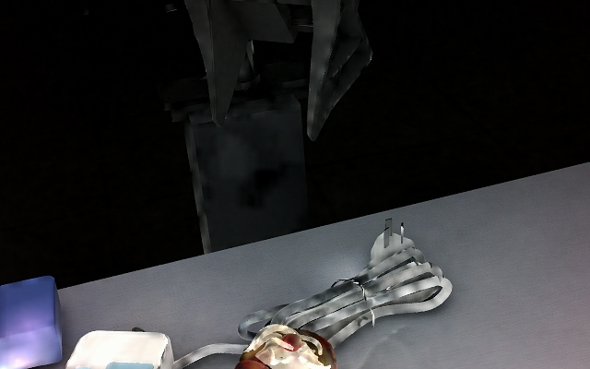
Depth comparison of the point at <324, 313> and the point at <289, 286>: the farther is the point at <289, 286>.
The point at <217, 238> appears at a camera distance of 103.4cm.
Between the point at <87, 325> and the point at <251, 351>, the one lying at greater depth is the point at <87, 325>.
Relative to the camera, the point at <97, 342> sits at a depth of 56.4cm.
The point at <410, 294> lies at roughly 62.3cm from the camera.
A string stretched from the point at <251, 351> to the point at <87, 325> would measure 18.4cm.
